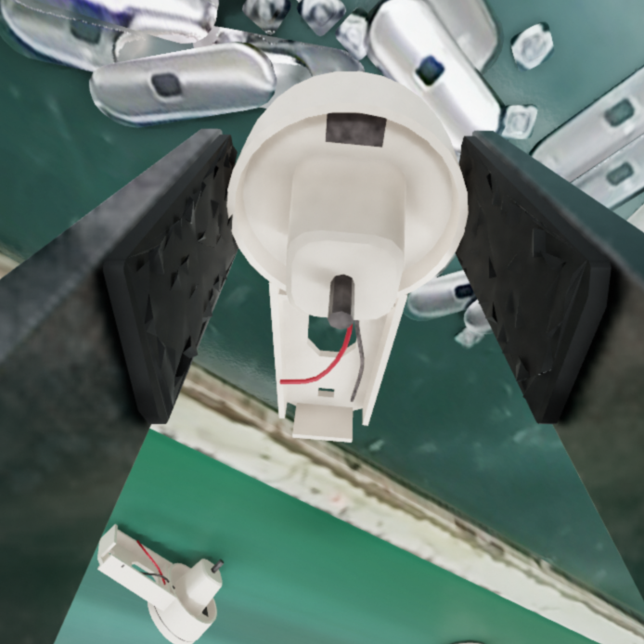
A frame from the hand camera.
Operator: Looking at this photo, what's the depth of the housing @ <379, 214>?
Robot: 2.7 in.
Operator: closest to cam between the point at <509, 216> and the oval cover @ <159, 86>?
Robot: The point at <509, 216>.
Operator: Camera distance of the point at <377, 349>?
Robot: 4.6 in.
Operator: Need the closer of the point at <409, 643> and the point at <329, 416> to the camera.
Robot: The point at <329, 416>.
Operator: Estimate the camera's range to the point at <363, 89>.
Robot: 2.8 in.
Operator: Can you tell if the point at <508, 218> is more than 4 in away from the camera? (yes/no)
Robot: No.
Operator: please estimate depth for the point at <538, 23>
Robot: 4.6 in.
